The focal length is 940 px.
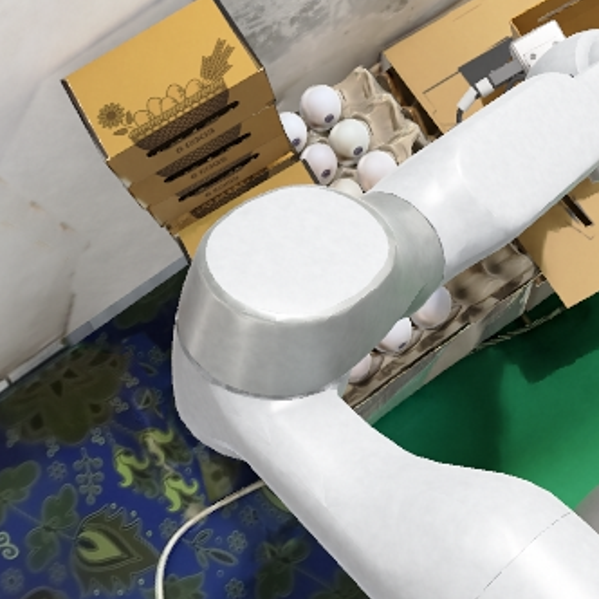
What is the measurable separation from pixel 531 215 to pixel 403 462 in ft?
0.64

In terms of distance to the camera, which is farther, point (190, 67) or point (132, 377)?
point (132, 377)

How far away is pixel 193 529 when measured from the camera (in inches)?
45.03

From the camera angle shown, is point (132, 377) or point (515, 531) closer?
point (515, 531)

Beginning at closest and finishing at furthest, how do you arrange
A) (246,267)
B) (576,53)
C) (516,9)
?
(246,267) → (576,53) → (516,9)

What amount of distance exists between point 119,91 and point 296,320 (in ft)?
1.39

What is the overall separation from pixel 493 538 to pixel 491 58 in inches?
30.99

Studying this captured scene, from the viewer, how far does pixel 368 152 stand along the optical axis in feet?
3.26

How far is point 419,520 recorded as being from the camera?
393 millimetres

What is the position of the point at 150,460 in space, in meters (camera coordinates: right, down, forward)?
(-0.184, 0.198, 1.172)

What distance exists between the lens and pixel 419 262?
1.633 feet

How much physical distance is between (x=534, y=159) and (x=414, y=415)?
0.62 metres

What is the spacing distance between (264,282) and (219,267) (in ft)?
0.07

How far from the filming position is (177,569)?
1135 mm

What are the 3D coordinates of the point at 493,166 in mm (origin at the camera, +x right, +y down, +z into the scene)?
(111, -76, 540)

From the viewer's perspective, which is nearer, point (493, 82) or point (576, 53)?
point (576, 53)

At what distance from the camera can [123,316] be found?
1.23 m

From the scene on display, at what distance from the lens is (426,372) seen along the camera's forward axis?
1084 mm

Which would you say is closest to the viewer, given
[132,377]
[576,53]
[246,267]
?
[246,267]

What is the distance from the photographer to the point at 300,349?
0.42 meters

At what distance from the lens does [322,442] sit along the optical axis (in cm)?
42.9

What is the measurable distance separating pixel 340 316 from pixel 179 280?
823 millimetres

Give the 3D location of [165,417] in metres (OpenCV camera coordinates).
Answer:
(-0.168, 0.147, 1.183)
